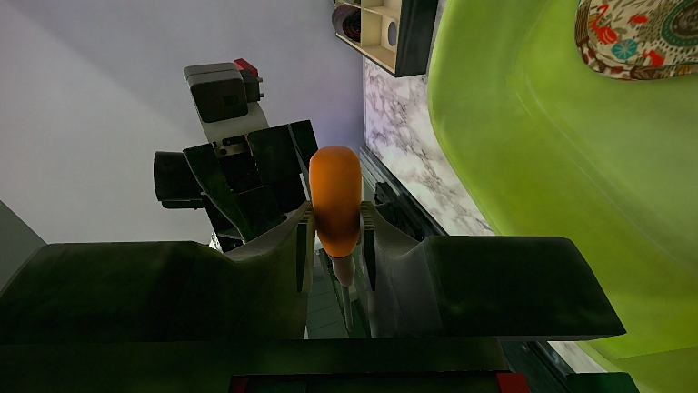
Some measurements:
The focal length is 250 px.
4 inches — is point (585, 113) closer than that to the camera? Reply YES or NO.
NO
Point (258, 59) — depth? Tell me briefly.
The camera is separated from point (258, 59) by 23.3 inches.
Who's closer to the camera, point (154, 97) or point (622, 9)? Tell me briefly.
Between point (154, 97) and point (622, 9), the one more in the foreground is point (622, 9).
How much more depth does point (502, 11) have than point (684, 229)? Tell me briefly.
Seen from the camera, point (502, 11) lies further off than point (684, 229) by about 1.9 inches.
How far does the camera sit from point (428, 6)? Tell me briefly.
Seen from the camera, point (428, 6) lies at a depth of 12.5 inches.
